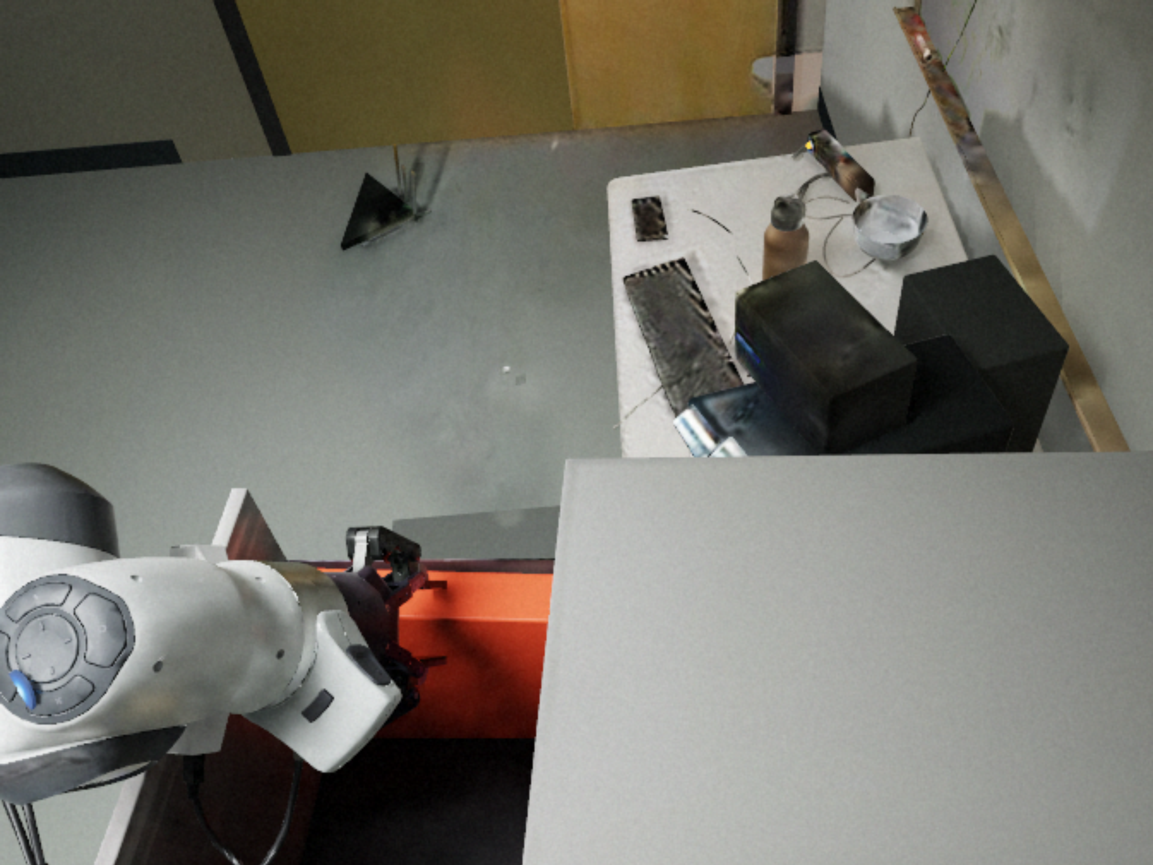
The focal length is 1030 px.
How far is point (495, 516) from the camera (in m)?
2.741
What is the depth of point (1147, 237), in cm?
148.0
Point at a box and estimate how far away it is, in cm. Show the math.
Location: (869, 386)
Opposite edges: (760, 282), (888, 432)
Apparent size = sqrt((888 - 760)**2 + (432 - 282)**2) = 197 px
Physical size ~ 26.2 cm
Depth = focal length * physical size / apparent size = 1030 * 26.2 / 197 = 137.0 cm
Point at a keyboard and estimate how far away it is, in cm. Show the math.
Location: (674, 331)
Opposite edges: (647, 348), (712, 317)
Apparent size = sqrt((712 - 647)**2 + (348 - 317)**2) = 72 px
Physical size ~ 15.0 cm
Depth = focal length * physical size / apparent size = 1030 * 15.0 / 72 = 214.6 cm
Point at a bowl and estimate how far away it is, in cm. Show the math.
Location: (895, 218)
Opposite edges: (853, 227), (926, 227)
Apparent size = 926 - 853 = 73 px
Physical size ~ 15.4 cm
Depth = focal length * physical size / apparent size = 1030 * 15.4 / 73 = 217.3 cm
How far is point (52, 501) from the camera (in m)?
0.559
